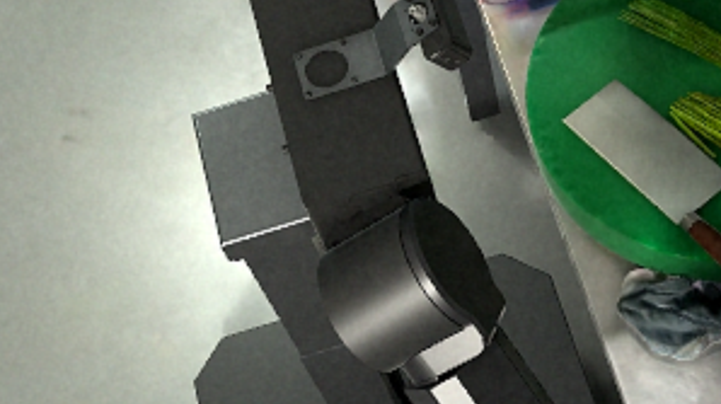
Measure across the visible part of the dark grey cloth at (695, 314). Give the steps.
True size ~ 9.5 cm
Edge pixels: (690, 360), (700, 280)
Apparent size = sqrt((700 - 690)**2 + (360 - 280)**2) = 81 px
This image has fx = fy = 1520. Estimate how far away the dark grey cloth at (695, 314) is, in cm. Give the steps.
Depth = focal length * true size / apparent size = 1520 * 9.5 / 81 = 178.3 cm
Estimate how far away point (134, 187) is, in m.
3.006
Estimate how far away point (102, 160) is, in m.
3.054
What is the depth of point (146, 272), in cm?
290.9
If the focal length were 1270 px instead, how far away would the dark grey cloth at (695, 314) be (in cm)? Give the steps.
Depth = focal length * true size / apparent size = 1270 * 9.5 / 81 = 149.0 cm
